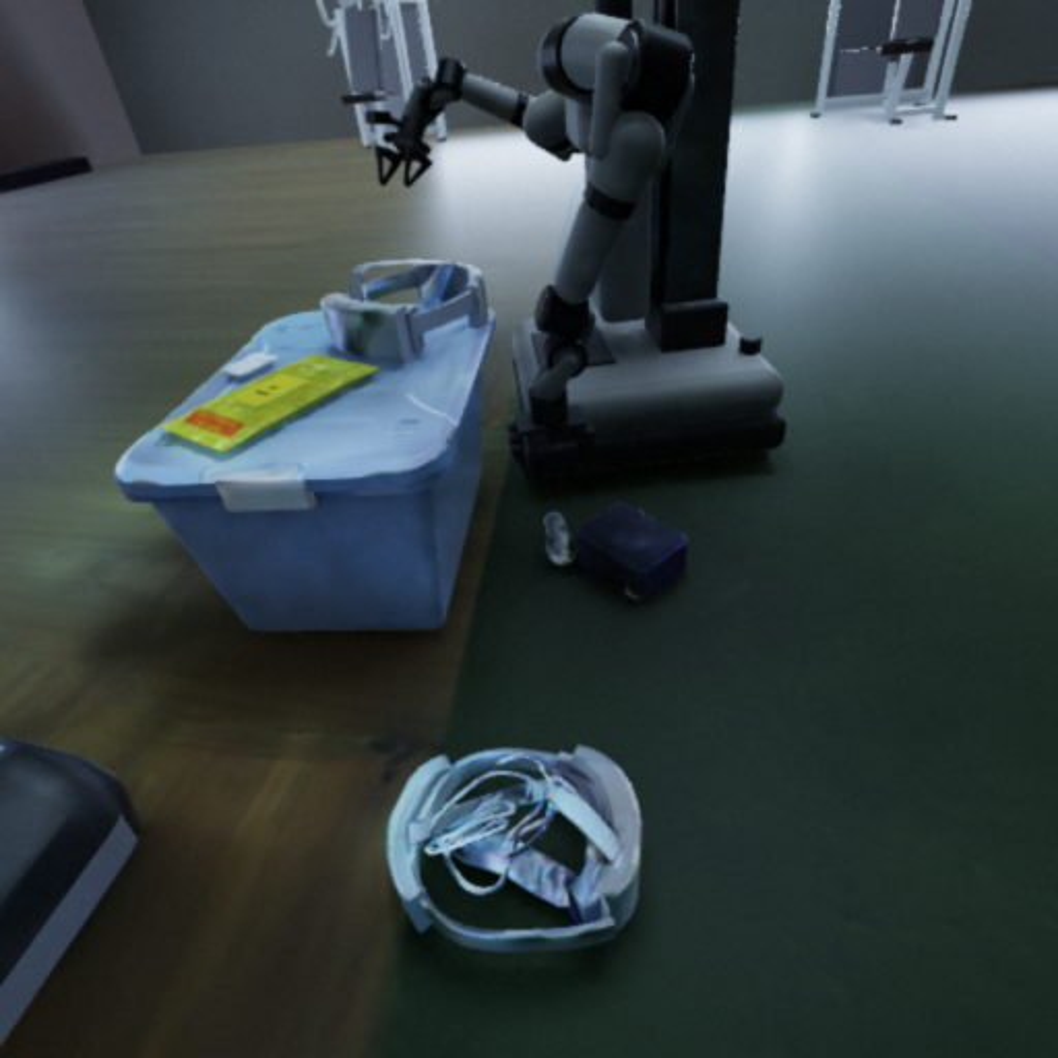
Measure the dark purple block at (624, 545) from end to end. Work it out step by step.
True size ≈ 16.3 cm
Endpoints: (586, 522), (675, 576)
Size in pixels = √((675 − 586)² + (576 − 522)²) = 104 px
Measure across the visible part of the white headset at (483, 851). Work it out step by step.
True size ≈ 25.1 cm
Endpoints: (386, 857), (640, 843)
Size in pixels = √((640 − 386)² + (857 − 843)²) = 254 px
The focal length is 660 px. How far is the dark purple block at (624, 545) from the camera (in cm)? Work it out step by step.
Depth = focal length × true size / size in pixels = 660 × 16.3 / 104 = 103.4 cm
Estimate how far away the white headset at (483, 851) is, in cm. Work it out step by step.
Depth = focal length × true size / size in pixels = 660 × 25.1 / 254 = 65.2 cm
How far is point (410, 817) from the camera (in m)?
0.691
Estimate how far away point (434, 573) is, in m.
0.910
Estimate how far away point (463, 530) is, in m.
1.133
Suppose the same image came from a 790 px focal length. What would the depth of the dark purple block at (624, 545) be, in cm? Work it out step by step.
Depth = focal length × true size / size in pixels = 790 × 16.3 / 104 = 123.8 cm
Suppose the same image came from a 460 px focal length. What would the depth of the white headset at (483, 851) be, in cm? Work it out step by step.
Depth = focal length × true size / size in pixels = 460 × 25.1 / 254 = 45.5 cm
